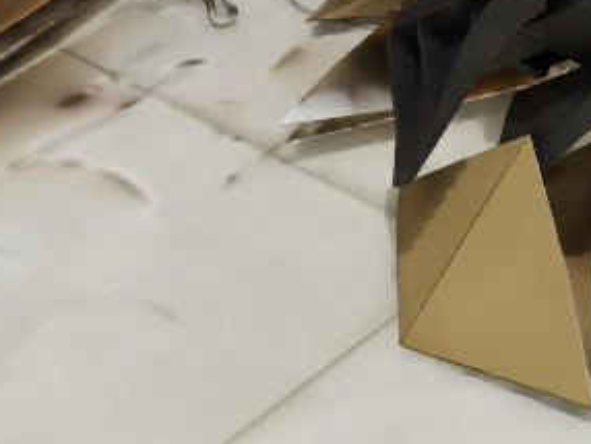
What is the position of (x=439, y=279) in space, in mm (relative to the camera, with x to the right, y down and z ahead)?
(69, 28, 2277)

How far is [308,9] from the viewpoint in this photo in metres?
2.507

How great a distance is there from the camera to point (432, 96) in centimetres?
227.6

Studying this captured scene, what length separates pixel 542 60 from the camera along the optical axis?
2332 mm

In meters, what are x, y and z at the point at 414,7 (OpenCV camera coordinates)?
(0.057, -0.103, 2.288)

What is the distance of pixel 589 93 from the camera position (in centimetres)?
227.9

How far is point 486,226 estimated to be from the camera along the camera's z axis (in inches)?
89.32

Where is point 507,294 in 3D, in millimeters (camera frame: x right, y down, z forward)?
(101, 34, 2261)

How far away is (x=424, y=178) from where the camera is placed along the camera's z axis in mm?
2320

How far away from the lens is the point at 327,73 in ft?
7.877

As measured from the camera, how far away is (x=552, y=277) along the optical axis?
225.3 centimetres

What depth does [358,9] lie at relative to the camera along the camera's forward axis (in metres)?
2.497

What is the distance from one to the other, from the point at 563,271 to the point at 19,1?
1.203 ft
